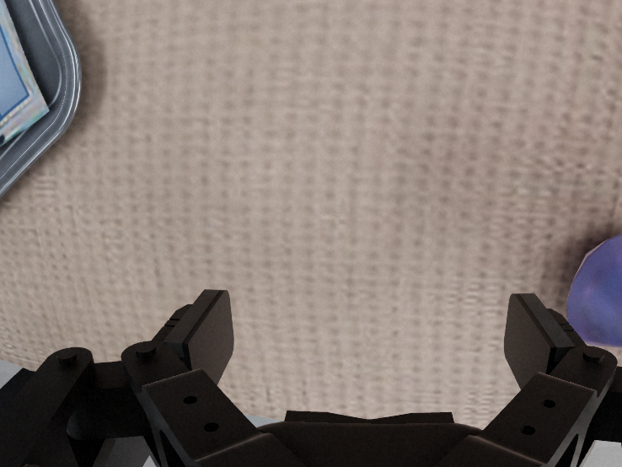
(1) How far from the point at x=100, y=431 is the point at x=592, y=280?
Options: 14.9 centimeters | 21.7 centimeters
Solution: 21.7 centimeters
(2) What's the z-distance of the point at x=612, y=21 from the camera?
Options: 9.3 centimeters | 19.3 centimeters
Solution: 19.3 centimeters
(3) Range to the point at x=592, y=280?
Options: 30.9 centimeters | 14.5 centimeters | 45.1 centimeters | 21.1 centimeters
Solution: 21.1 centimeters
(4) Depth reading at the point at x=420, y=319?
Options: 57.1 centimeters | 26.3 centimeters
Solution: 26.3 centimeters
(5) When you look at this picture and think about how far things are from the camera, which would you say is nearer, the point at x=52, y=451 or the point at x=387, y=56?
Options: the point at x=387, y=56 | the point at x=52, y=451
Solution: the point at x=52, y=451
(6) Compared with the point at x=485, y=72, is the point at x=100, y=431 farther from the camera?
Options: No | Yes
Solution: No
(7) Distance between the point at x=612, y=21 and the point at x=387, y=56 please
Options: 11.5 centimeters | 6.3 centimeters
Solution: 11.5 centimeters
